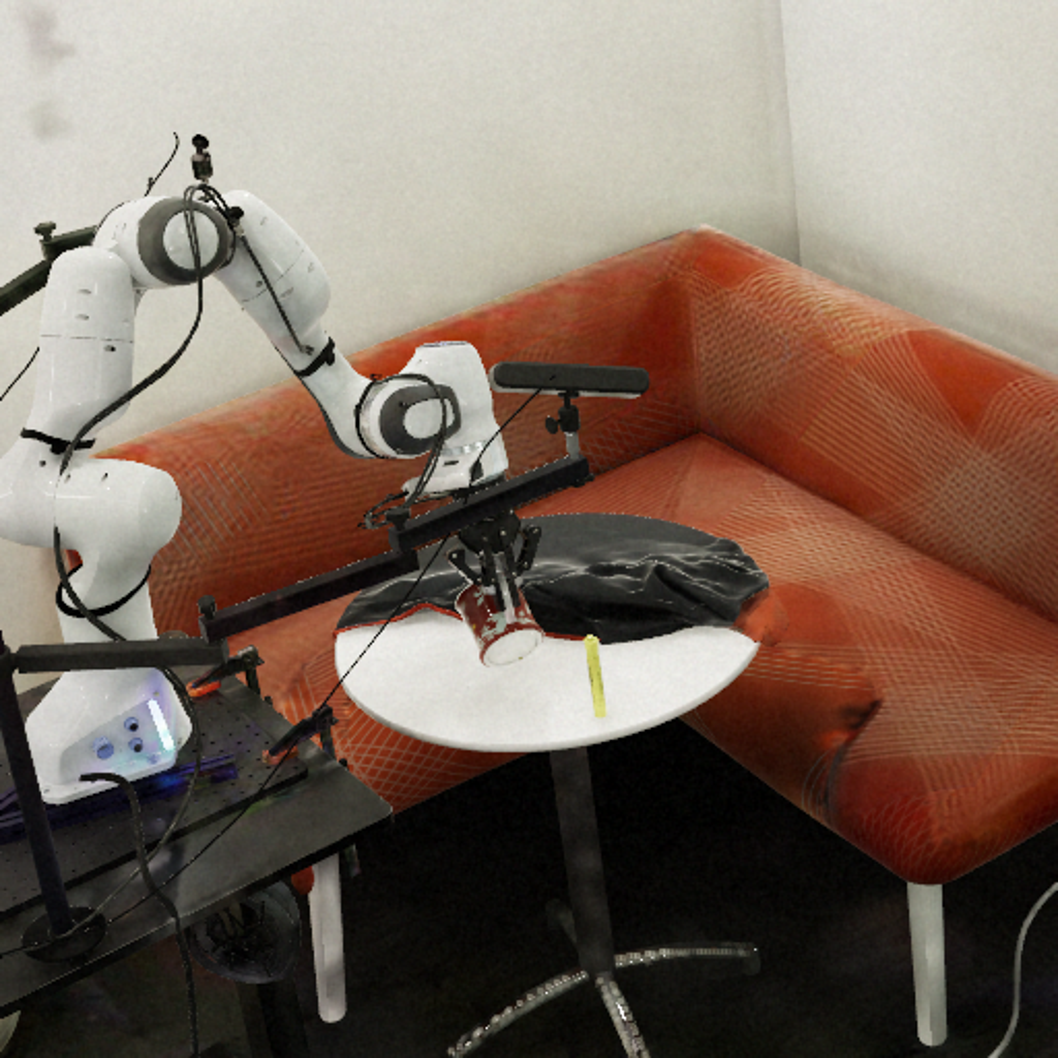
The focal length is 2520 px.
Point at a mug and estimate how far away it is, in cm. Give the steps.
Location: (521, 635)
Edges: (469, 634), (526, 602)
Size in the image = √((526 - 469)² + (634 - 602)²) = 65 px
Physical size ≈ 8.6 cm
Depth = focal length × physical size / size in the image = 2520 × 8.6 / 65 = 333.4 cm
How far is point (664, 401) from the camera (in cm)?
446.9
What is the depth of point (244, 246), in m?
3.00
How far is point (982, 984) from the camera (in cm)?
379.5
